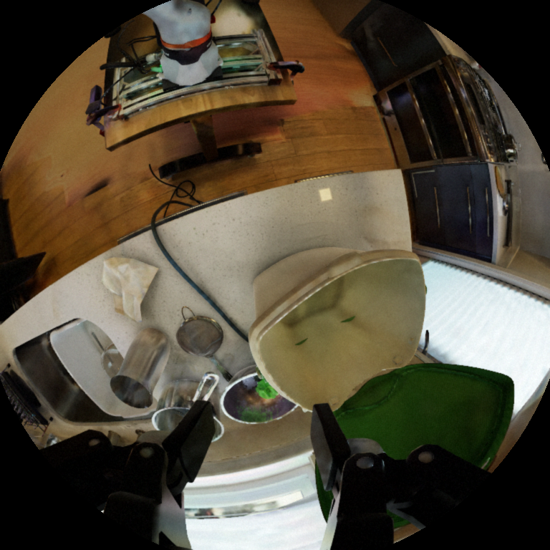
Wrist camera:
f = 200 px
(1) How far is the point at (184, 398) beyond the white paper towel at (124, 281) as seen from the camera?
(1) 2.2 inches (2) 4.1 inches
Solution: 1
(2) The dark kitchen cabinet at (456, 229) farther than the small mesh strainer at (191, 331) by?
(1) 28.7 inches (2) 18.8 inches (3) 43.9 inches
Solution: 1
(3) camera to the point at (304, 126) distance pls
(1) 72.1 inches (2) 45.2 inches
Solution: 2
